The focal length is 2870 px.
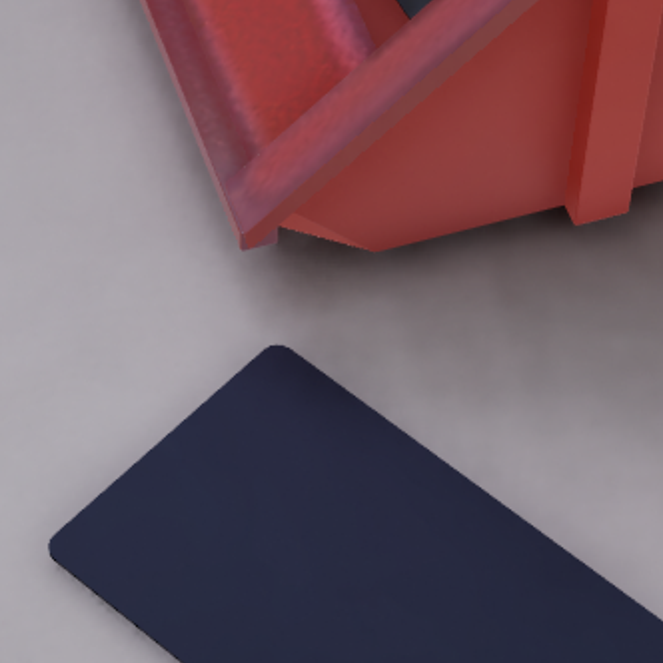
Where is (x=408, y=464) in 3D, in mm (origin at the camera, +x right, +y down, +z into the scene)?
(12, 21, 451)

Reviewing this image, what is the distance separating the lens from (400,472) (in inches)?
17.73

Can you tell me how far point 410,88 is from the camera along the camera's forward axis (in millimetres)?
433

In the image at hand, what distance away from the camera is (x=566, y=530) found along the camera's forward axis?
447 mm

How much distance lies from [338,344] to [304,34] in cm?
5.1

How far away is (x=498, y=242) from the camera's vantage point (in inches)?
18.95

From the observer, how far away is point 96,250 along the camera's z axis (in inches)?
18.82

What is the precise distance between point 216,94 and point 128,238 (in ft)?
0.102

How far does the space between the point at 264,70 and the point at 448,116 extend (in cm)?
3.2

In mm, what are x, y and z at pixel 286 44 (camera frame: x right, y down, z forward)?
(-7, -47, 465)

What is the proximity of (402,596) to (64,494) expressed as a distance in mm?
56

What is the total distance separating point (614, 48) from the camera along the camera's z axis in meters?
0.448

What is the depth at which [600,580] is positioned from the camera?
0.440 metres

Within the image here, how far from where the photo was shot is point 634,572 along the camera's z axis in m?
0.443

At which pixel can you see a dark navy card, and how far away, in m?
(348, 520), 0.445 m
